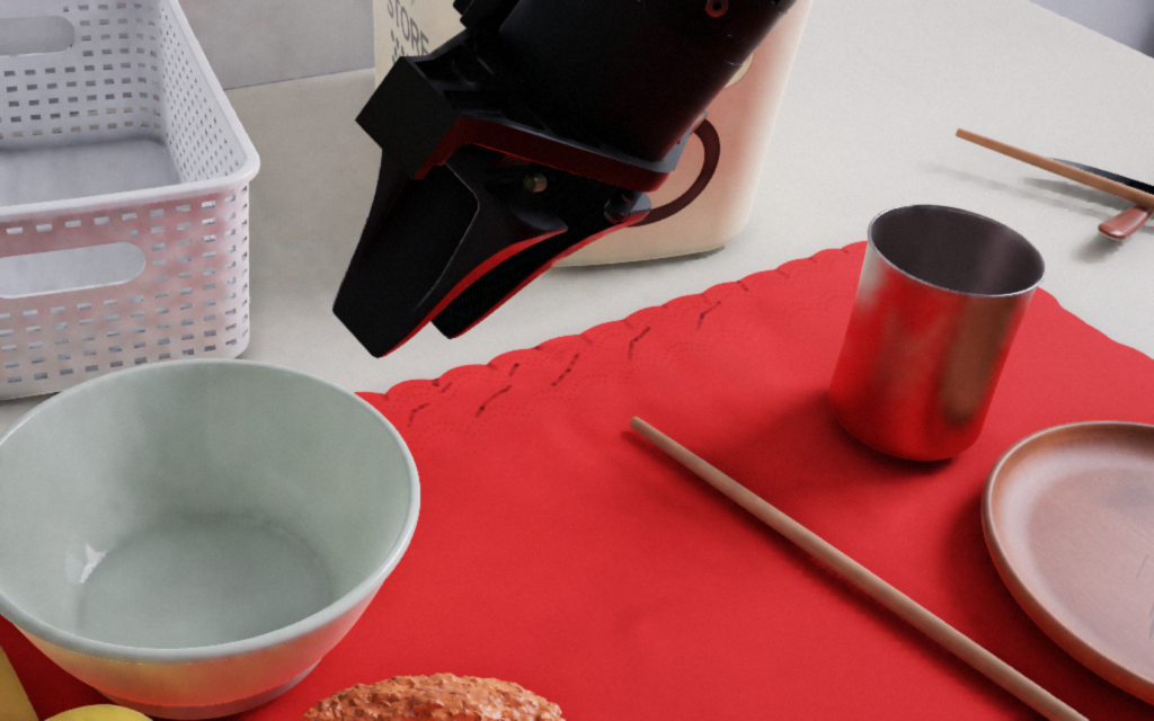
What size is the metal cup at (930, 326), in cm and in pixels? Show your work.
Real size ≈ 10.1 cm
Edge pixels: (888, 453), (969, 210)
Size in pixels = √((969 − 888)² + (453 − 210)²) = 256 px
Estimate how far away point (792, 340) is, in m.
0.580
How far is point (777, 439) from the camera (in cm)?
52.0
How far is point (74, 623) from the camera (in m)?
0.394
